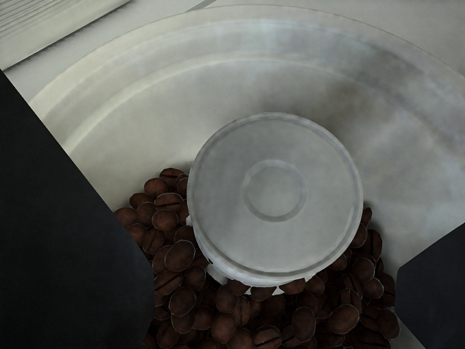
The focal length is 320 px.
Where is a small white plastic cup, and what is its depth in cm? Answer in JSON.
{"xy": [260, 184], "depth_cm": 6.8}
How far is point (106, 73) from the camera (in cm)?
9.1
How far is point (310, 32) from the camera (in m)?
0.097
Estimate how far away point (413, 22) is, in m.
0.163
